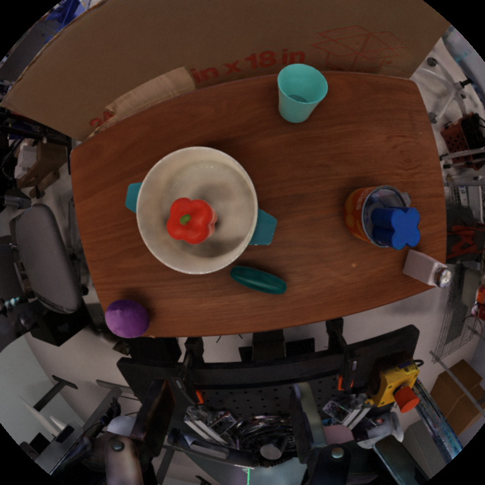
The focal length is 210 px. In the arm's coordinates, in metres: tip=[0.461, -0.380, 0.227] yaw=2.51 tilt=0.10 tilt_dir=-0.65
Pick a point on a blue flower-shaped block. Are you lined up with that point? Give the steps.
Blue flower-shaped block: at (389, 227)
Spot straight below the gripper: (249, 283)
Error right in the image ≈ 0.129 m
Error up in the image ≈ 0.074 m
Image right, in the arm's axes = (cos(yaw), sin(yaw)) = (cos(2.51), sin(2.51)) = (-0.807, 0.590)
Image up, in the arm's axes = (-sin(yaw), cos(yaw)) = (-0.590, -0.807)
Move = error right * image right + error up * image up = 0.129 * (-0.807, 0.590) + 0.074 * (-0.590, -0.807) = (-0.148, 0.016) m
Goal = tip + move = (0.461, -0.380) + (-0.148, 0.016) = (0.313, -0.364) m
Distance to move = sqrt((-0.148)^2 + 0.016^2) = 0.149 m
Lined up (within 0.02 m)? 0.149 >= 0.02, so no
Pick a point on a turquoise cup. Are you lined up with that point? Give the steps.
Turquoise cup: at (299, 84)
Spot straight below the gripper: (249, 283)
Error right in the image ≈ 0.056 m
Error up in the image ≈ 0.230 m
Image right, in the arm's axes = (cos(yaw), sin(yaw)) = (cos(2.51), sin(2.51)) = (-0.807, 0.590)
Image up, in the arm's axes = (-sin(yaw), cos(yaw)) = (-0.590, -0.807)
Move = error right * image right + error up * image up = 0.056 * (-0.807, 0.590) + 0.230 * (-0.590, -0.807) = (-0.181, -0.153) m
Goal = tip + move = (0.461, -0.380) + (-0.181, -0.153) = (0.280, -0.533) m
Distance to move = sqrt((-0.181)^2 + (-0.153)^2) = 0.237 m
Lined up (within 0.02 m)? 0.237 >= 0.02, so no
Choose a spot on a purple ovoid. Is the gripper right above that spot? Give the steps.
Purple ovoid: at (125, 314)
Spot straight below the gripper: (249, 283)
Error right in the image ≈ -0.164 m
Error up in the image ≈ -0.049 m
Image right, in the arm's axes = (cos(yaw), sin(yaw)) = (cos(2.51), sin(2.51)) = (-0.807, 0.590)
Image up, in the arm's axes = (-sin(yaw), cos(yaw)) = (-0.590, -0.807)
Move = error right * image right + error up * image up = -0.164 * (-0.807, 0.590) + (-0.049) * (-0.590, -0.807) = (0.161, -0.057) m
Goal = tip + move = (0.461, -0.380) + (0.161, -0.057) = (0.622, -0.437) m
Distance to move = sqrt(0.161^2 + (-0.057)^2) = 0.171 m
Lined up (within 0.02 m)? 0.171 >= 0.02, so no
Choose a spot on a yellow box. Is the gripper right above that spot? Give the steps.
Yellow box: at (393, 381)
Spot straight below the gripper: (249, 283)
Error right in the image ≈ 0.238 m
Error up in the image ≈ -0.171 m
Image right, in the arm's axes = (cos(yaw), sin(yaw)) = (cos(2.51), sin(2.51)) = (-0.807, 0.590)
Image up, in the arm's axes = (-sin(yaw), cos(yaw)) = (-0.590, -0.807)
Move = error right * image right + error up * image up = 0.238 * (-0.807, 0.590) + (-0.171) * (-0.590, -0.807) = (-0.091, 0.278) m
Goal = tip + move = (0.461, -0.380) + (-0.091, 0.278) = (0.370, -0.102) m
Distance to move = sqrt((-0.091)^2 + 0.278^2) = 0.293 m
Lined up (within 0.02 m)? 0.293 >= 0.02, so no
